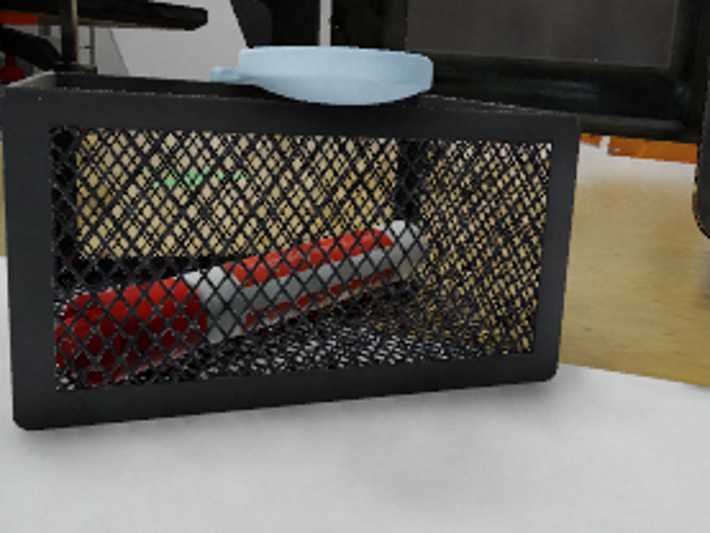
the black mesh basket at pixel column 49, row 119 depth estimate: 13.6 cm
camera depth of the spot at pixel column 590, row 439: 15.1 cm
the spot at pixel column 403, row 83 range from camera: 12.8 cm
